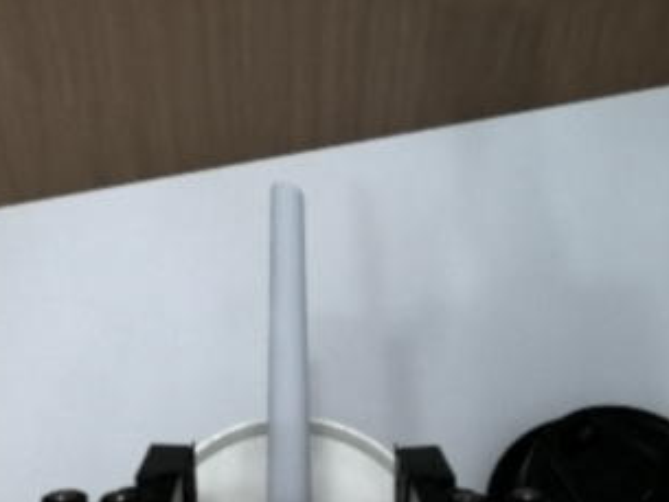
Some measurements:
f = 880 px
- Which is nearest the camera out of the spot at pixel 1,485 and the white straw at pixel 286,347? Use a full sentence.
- Of the spot at pixel 1,485 and the white straw at pixel 286,347, the camera is closer to the white straw at pixel 286,347.
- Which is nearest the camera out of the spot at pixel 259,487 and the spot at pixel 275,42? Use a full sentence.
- Of the spot at pixel 259,487 and the spot at pixel 275,42, the camera is closer to the spot at pixel 259,487.
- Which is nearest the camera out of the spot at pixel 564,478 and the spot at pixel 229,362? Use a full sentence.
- Of the spot at pixel 564,478 and the spot at pixel 229,362, the camera is closer to the spot at pixel 564,478.
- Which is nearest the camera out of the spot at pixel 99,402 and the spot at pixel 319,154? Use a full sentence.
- Of the spot at pixel 99,402 and the spot at pixel 319,154, the camera is closer to the spot at pixel 99,402.
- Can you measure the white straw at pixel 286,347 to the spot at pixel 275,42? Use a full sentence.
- In the real scene, the white straw at pixel 286,347 and the spot at pixel 275,42 are separated by 219 mm, point to point.
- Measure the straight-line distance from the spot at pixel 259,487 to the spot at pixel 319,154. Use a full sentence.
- Between the spot at pixel 259,487 and the spot at pixel 319,154, the distance is 260 mm.
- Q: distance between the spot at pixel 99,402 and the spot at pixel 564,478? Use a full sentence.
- Measured point to point, the spot at pixel 99,402 and the spot at pixel 564,478 are 163 mm apart.
